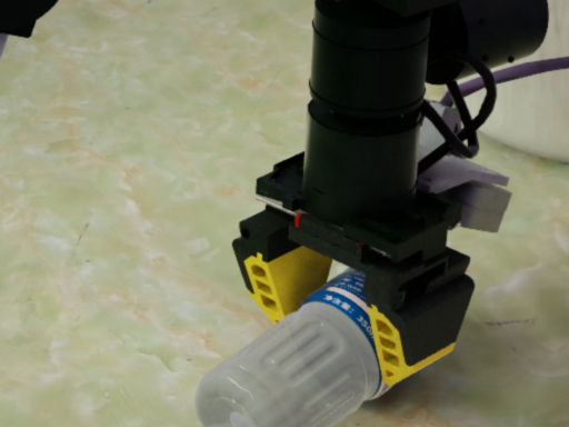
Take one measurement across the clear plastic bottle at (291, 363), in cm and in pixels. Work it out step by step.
True span ≈ 6.0 cm
Opposite edges: (267, 330), (335, 425)
Span in pixels = sqrt((335 - 267)^2 + (425 - 330)^2) = 117 px
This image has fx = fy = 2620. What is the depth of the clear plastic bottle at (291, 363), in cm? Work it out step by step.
Distance from the camera = focal length * true span / span in pixels = 2620 * 6.0 / 117 = 134.4 cm
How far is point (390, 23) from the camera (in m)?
1.262
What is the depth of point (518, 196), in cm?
153.5
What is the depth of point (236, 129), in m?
1.605
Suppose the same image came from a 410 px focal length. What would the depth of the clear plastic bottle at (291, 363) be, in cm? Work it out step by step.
Distance from the camera = focal length * true span / span in pixels = 410 * 6.0 / 117 = 21.0 cm
